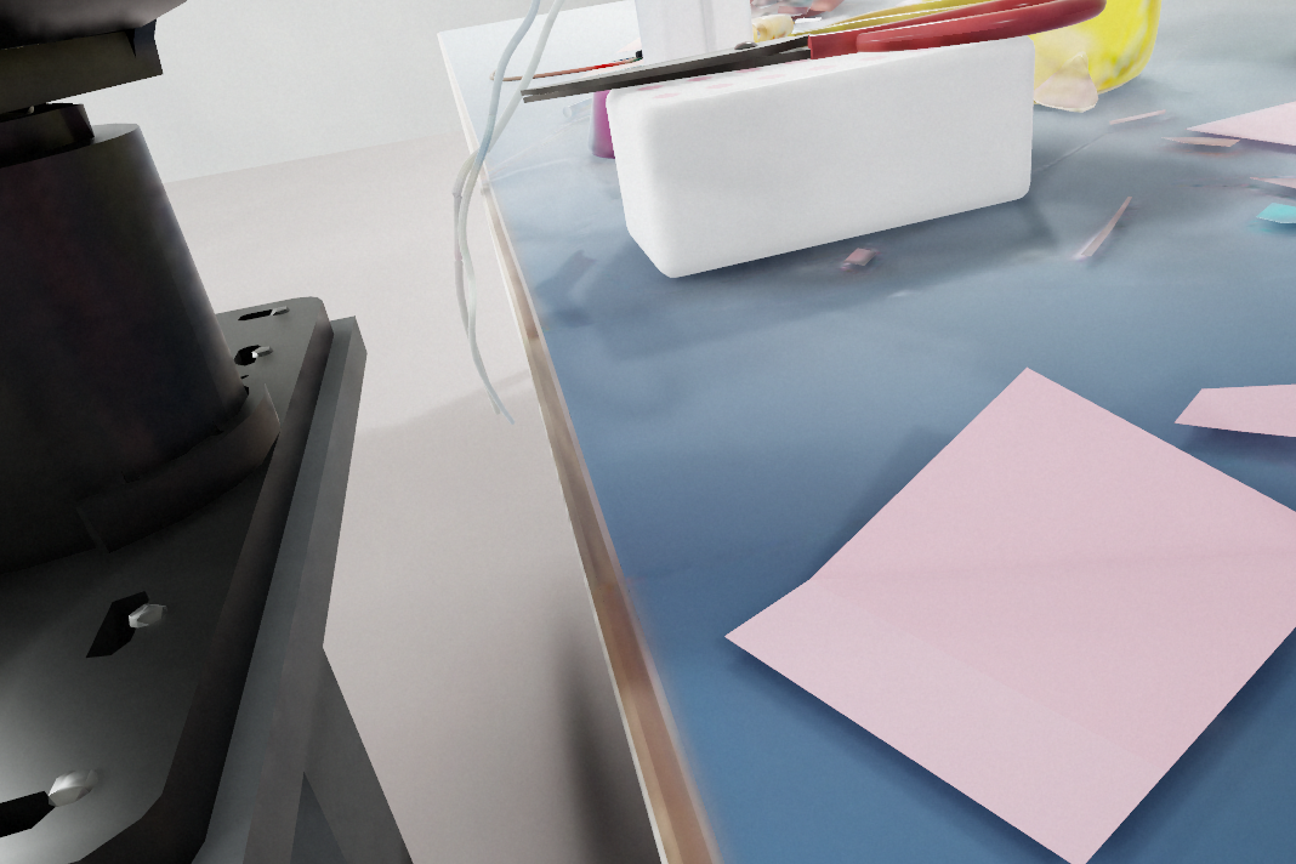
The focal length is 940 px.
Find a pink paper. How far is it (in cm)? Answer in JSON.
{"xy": [985, 739], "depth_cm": 11.3}
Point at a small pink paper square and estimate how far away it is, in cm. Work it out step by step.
Location: (1129, 618)
Opposite edges: (917, 473), (1265, 660)
Apparent span = sqrt((1265 - 917)**2 + (660 - 473)**2) = 395 px
Real span ~ 5.5 cm
Depth = focal length * real span / apparent span = 940 * 5.5 / 395 = 13.1 cm
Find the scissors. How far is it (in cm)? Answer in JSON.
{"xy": [985, 24], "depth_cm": 29.1}
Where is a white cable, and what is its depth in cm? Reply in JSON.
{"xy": [464, 233], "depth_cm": 46.9}
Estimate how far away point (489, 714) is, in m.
1.208
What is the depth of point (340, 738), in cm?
22.5
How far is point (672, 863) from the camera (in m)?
0.110
